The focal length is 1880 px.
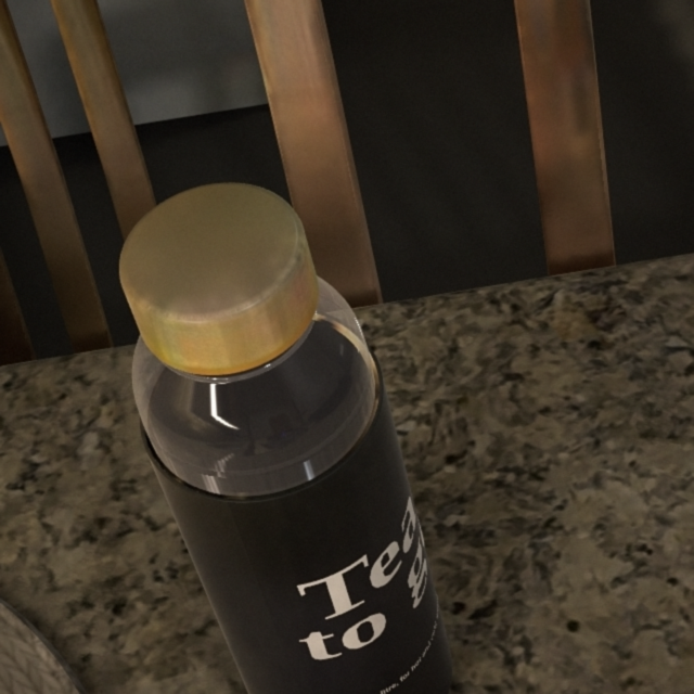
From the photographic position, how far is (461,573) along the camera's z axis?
0.69m

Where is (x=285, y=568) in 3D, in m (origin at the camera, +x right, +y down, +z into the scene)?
(-0.018, 0.064, 0.545)

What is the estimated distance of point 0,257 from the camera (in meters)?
1.02

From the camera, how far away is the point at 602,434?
0.72m

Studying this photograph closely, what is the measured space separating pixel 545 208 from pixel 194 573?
1.108 ft

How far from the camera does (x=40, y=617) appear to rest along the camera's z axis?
706mm

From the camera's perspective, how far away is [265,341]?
488 mm

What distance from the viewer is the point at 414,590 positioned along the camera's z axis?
59.2cm

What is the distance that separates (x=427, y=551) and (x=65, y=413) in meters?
0.17

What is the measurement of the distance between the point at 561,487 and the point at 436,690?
10.6 cm

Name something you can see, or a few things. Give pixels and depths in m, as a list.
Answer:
- chair (574, 178): 0.954 m

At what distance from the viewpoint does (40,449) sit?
0.76 m

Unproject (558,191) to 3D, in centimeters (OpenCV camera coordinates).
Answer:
(10.8, -7.9, 95.7)

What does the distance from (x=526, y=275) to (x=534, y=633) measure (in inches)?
57.76

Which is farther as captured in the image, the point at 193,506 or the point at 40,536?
the point at 40,536

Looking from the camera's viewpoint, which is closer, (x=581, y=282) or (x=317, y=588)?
(x=317, y=588)

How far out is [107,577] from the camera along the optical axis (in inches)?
28.07
